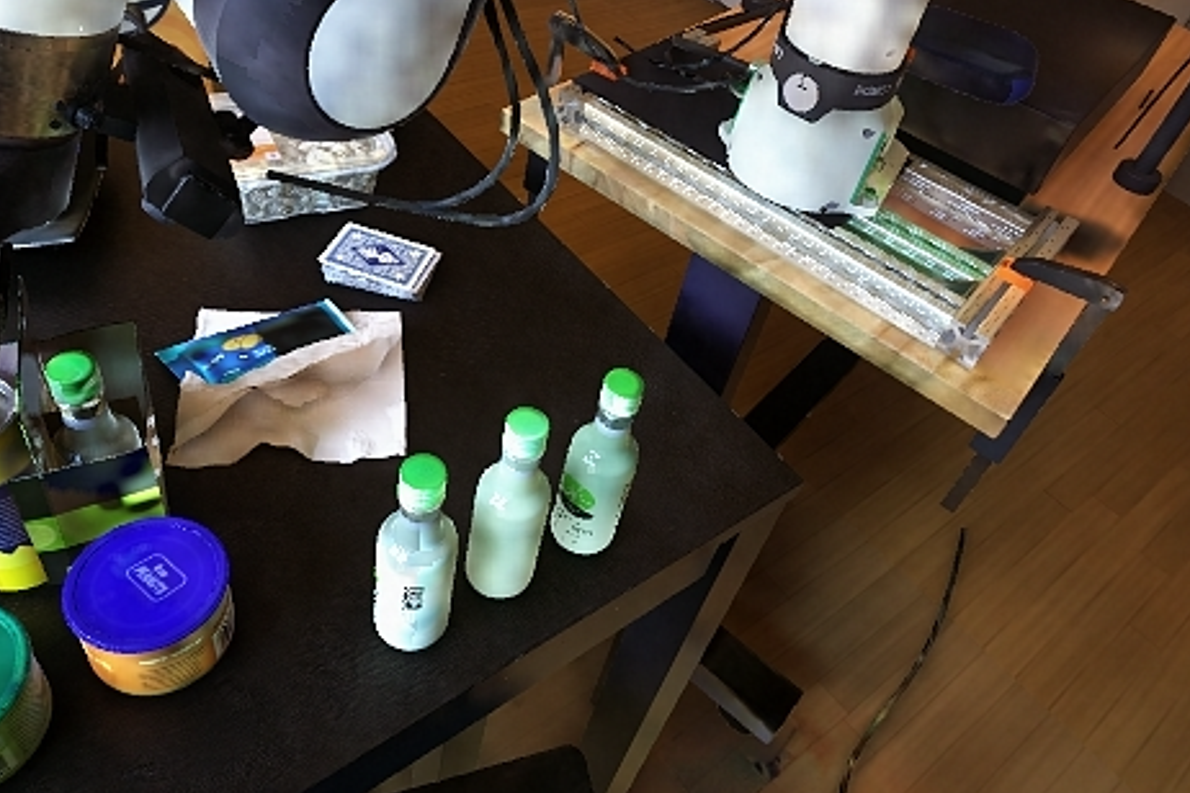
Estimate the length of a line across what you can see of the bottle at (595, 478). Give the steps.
Real span ≈ 4.6 cm
Edges: (564, 470), (630, 487)
Span in the image = √((630 - 564)² + (487 - 470)²) = 68 px
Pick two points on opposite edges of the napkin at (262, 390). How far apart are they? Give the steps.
Real span ≈ 16.9 cm
Edges: (180, 393), (403, 385)
Span in the image = √((403 - 180)² + (393 - 385)²) = 223 px
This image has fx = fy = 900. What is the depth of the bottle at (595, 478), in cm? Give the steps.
Depth = focal length · real span / span in the image = 900 · 4.6 / 68 = 60.9 cm
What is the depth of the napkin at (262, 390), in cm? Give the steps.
Depth = focal length · real span / span in the image = 900 · 16.9 / 223 = 68.2 cm
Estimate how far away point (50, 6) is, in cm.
33.5
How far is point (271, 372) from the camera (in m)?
0.703
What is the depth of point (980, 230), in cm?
95.8
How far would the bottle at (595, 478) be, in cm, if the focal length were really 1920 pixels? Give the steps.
Depth = focal length · real span / span in the image = 1920 · 4.6 / 68 = 129.9 cm
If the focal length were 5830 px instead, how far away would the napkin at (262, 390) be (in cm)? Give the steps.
Depth = focal length · real span / span in the image = 5830 · 16.9 / 223 = 441.8 cm
